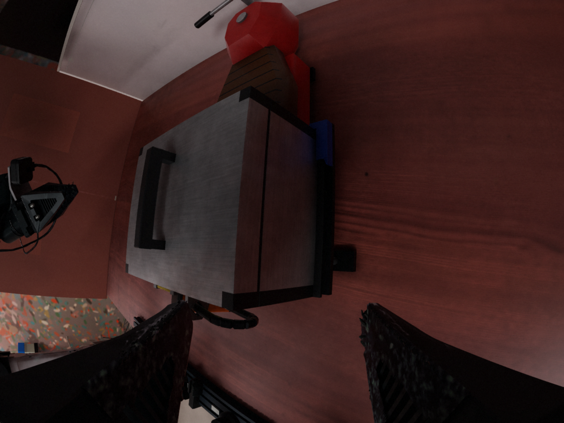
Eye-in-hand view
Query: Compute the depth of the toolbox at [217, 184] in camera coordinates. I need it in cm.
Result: I'd say 20.0cm.
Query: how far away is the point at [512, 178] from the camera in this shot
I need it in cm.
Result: Estimated at 20.3cm.
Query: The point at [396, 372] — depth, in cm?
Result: Close to 6.1cm.
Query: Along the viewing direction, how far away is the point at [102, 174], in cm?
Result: Approximately 84.3cm.
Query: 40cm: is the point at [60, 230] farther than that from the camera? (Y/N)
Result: Y
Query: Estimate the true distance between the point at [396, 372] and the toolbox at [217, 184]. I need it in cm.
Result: Approximately 17.4cm.
